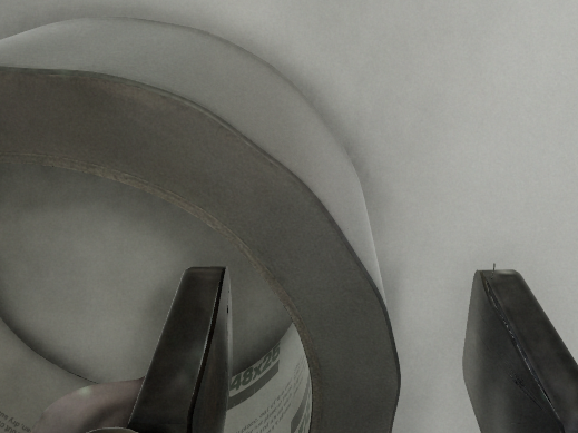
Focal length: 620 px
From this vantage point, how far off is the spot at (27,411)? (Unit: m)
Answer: The spot at (27,411) sits 0.135 m from the camera.
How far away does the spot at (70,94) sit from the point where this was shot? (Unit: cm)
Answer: The distance from the camera to the spot at (70,94) is 7.4 cm.
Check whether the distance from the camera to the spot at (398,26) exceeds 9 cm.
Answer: Yep.
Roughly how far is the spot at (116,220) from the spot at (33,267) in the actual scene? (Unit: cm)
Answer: Going straight from the spot at (116,220) to the spot at (33,267) covers 2.3 cm.
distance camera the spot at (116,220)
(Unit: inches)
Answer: Along the camera's viewing axis, the spot at (116,220) is 5.4 in out.
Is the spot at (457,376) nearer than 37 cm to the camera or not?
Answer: Yep.
